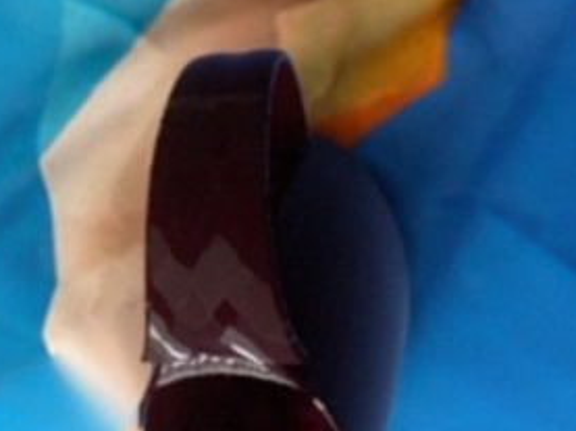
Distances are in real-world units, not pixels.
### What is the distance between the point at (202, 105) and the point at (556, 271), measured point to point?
About 208 mm.

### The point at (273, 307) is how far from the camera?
I'd estimate 144 mm.

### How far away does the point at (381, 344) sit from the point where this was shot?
It's roughly 209 mm from the lens.

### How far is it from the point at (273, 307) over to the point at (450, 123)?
My estimate is 153 mm.

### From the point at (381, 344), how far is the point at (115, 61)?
181 mm

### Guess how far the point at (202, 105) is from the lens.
It's roughly 156 mm from the lens.

